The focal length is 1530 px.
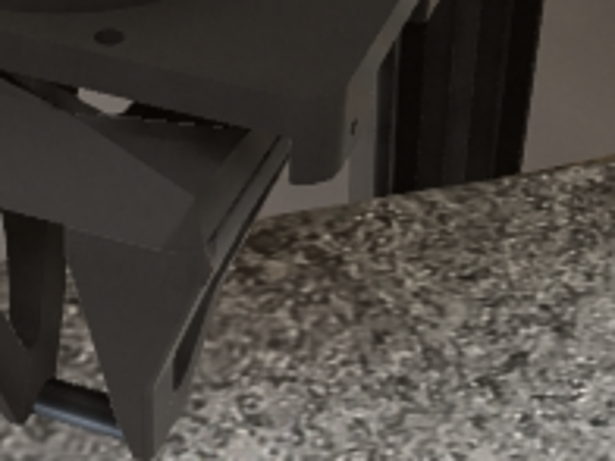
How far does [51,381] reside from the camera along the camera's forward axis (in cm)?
28.6

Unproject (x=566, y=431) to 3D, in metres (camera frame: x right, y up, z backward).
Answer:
(0.069, -0.054, -0.407)

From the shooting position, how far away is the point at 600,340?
43.0 centimetres

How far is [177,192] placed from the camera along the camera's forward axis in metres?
0.200

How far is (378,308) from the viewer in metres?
0.438

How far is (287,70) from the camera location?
19.0 cm

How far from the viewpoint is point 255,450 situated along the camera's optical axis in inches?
15.86

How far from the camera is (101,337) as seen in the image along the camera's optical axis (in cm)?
23.1

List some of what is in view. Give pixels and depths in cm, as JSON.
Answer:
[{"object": "small black cylinder", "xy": [67, 396], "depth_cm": 28.3}]

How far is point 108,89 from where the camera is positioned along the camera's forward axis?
0.635 ft

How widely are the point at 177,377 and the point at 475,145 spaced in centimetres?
75.4

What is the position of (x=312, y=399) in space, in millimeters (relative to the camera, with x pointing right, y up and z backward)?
(1, -46, -415)

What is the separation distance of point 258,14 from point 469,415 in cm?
23.0
